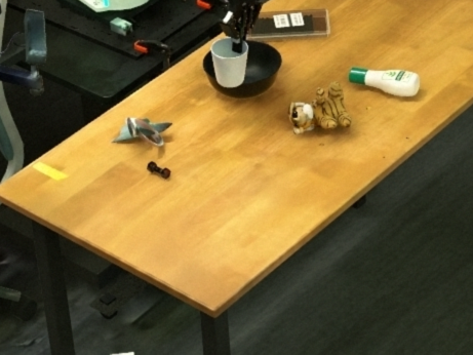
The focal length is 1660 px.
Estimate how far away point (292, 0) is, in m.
3.91
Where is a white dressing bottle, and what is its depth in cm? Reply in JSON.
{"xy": [402, 82], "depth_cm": 351.9}
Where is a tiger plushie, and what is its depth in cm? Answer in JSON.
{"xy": [318, 112], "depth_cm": 345.0}
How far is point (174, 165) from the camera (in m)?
3.41
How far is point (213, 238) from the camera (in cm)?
320.7
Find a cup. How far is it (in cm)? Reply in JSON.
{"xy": [224, 65], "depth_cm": 341.0}
